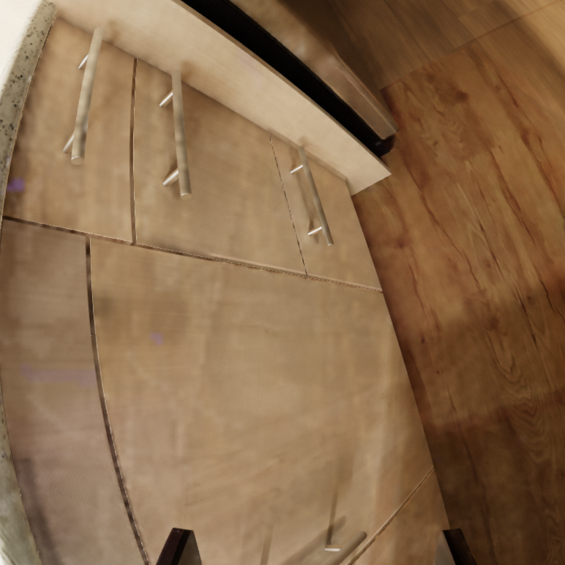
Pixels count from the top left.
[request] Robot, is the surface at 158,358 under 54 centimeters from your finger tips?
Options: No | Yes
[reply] Yes
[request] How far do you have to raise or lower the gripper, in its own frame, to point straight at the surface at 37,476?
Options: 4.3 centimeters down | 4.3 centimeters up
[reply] 4.3 centimeters down
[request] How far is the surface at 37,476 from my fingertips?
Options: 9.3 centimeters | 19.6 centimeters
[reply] 19.6 centimeters
